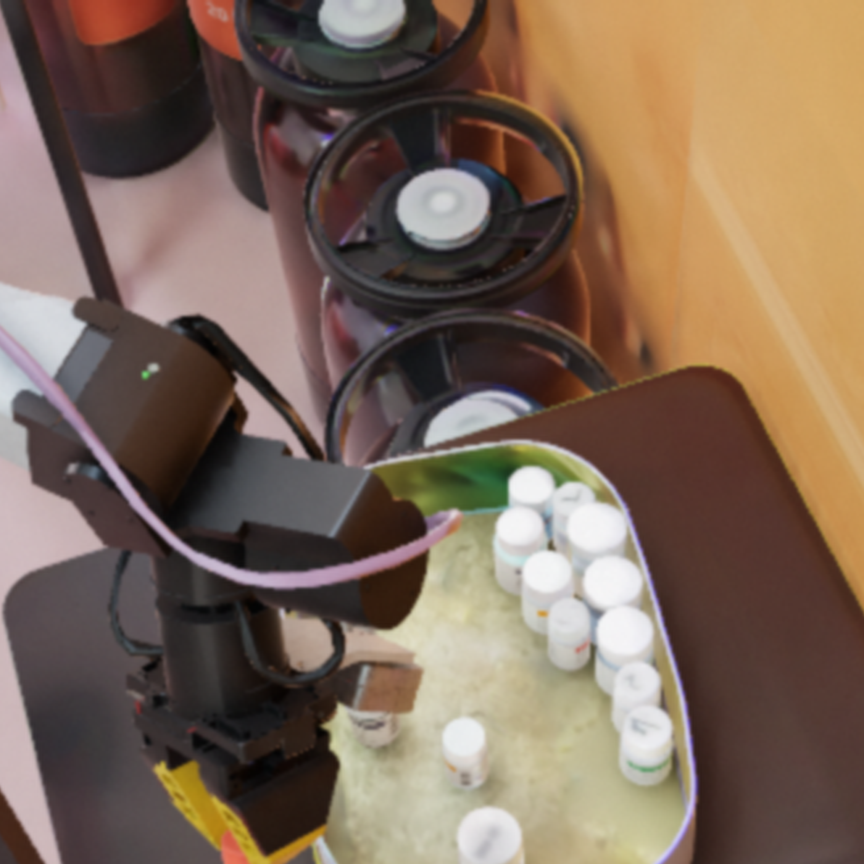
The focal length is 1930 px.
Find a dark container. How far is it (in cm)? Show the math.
Location: (496, 259)
Edge pixels: (313, 253), (581, 203)
Apparent size = sqrt((581 - 313)^2 + (253 - 203)^2) = 273 px
Real size: about 21.9 cm
Distance = focal length * real size / apparent size = 1930 * 21.9 / 273 = 154.8 cm
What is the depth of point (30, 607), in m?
1.236
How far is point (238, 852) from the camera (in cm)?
92.8
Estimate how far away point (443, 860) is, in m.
1.105
